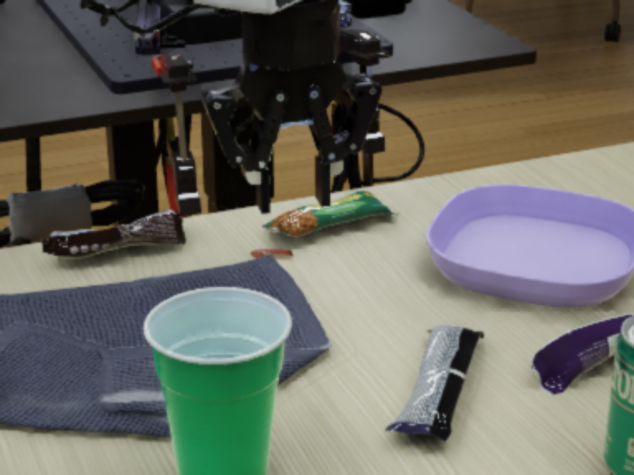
Q: What depth would a depth sensor at the camera report for the green snack package @ [349, 208]? (in cm) Digits only.
A: 119
Q: What depth does the camera see the black silver snack bar @ [433, 390] at? (in cm) Digits only.
A: 92
Q: Find the real distance, not the image one, between the green snack package @ [349, 208] and the purple wrapped candy bar @ [565, 358]. (in cm) Digits only.
A: 30
